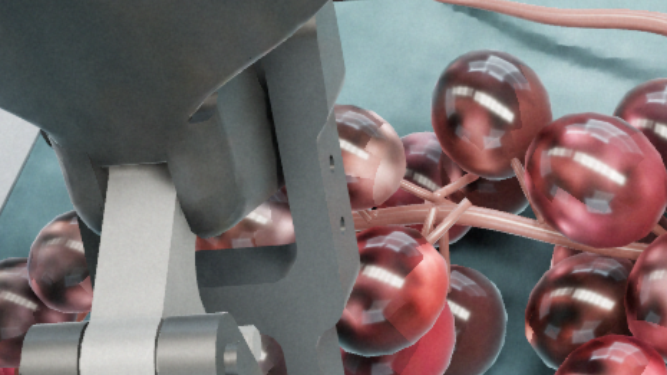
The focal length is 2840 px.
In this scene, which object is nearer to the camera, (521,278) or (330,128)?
(330,128)

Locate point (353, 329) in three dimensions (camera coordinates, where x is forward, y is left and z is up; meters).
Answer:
(0.434, -0.003, -0.022)

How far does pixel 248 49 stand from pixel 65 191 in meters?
0.19

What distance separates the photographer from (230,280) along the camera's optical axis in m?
0.38

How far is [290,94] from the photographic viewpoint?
0.36 meters

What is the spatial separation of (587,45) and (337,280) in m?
0.13

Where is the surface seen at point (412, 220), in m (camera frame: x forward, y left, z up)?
(0.446, -0.012, -0.005)

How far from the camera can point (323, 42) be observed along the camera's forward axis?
36.2 cm

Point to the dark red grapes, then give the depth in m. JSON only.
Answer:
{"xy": [634, 262], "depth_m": 0.444}

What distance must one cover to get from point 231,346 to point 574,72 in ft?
0.55

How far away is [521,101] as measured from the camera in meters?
0.45

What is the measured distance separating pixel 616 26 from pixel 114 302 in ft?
0.50

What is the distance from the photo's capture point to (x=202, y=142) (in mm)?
342

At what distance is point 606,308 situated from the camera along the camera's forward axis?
1.436 ft

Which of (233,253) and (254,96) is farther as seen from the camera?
(233,253)

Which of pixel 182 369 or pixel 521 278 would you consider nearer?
pixel 182 369

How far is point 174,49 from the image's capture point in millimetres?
323

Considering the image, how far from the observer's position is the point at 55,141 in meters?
0.34
